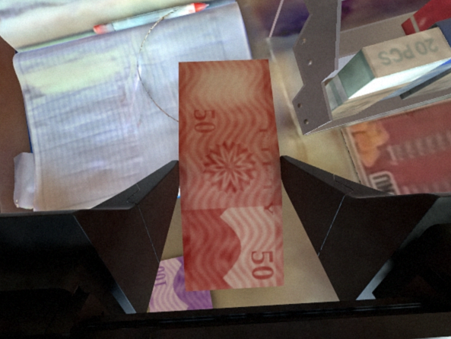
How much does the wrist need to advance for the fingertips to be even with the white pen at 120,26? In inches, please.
Projected onto the approach axis, the distance from the fingertips to the white pen at 120,26 comes to 6.2 in.
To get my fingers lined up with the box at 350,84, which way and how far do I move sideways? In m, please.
Laterally, the box at 350,84 lies away from the gripper tips by 0.096 m right.
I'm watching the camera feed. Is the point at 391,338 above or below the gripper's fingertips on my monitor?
The point at 391,338 appears below the gripper's fingertips in the 2D image.
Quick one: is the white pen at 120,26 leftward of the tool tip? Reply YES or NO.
YES
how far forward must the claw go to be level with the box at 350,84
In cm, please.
Moving straight along its axis, the tool tip reaches the level of the box at 350,84 after 4.2 cm.
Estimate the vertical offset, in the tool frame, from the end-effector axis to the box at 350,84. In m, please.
The up/down offset of the box at 350,84 from the tool axis, in the tool frame, is 0.044 m up.
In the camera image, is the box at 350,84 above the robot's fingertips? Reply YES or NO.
YES.
